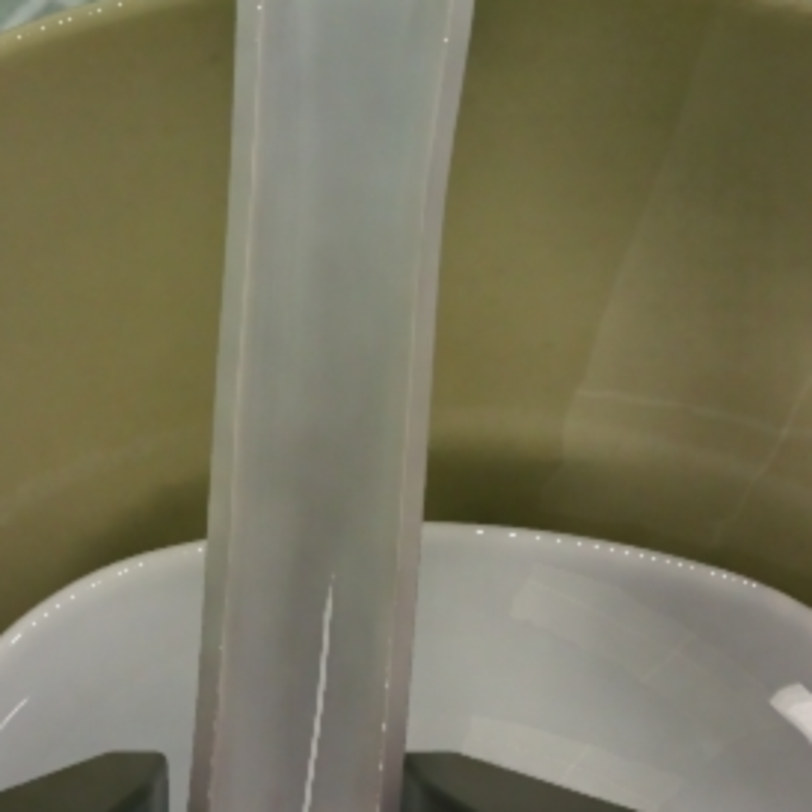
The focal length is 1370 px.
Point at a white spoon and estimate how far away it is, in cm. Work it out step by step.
Location: (318, 247)
Opposite edges: (216, 389), (429, 402)
Size in the image = √((429 - 216)² + (402 - 389)²) = 213 px
Real size ≈ 1.3 cm
Distance = focal length · real size / size in the image = 1370 · 1.3 / 213 = 8.4 cm
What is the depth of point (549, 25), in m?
0.142
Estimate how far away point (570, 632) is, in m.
0.162
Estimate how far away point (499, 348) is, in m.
0.166
